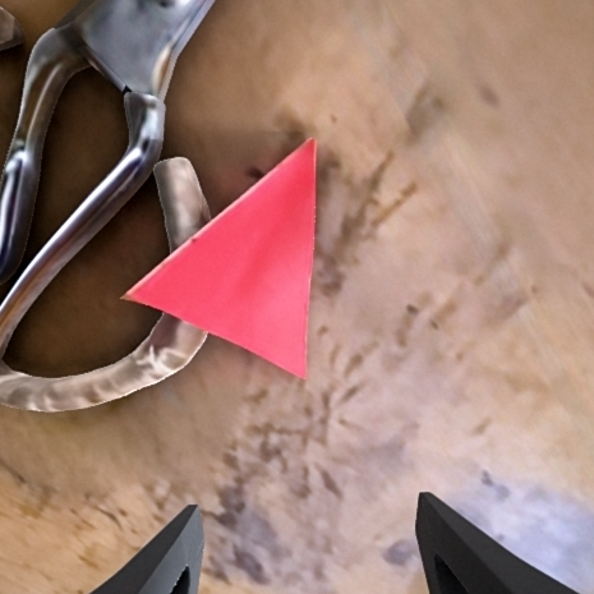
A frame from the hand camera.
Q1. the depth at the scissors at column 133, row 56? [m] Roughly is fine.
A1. 0.12 metres

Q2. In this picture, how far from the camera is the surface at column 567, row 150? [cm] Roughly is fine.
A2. 14 centimetres

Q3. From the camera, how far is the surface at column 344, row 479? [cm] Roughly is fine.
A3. 16 centimetres

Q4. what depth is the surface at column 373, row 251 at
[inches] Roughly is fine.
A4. 6 inches

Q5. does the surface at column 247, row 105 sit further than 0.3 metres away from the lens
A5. No

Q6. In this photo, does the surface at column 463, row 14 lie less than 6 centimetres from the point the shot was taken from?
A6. No

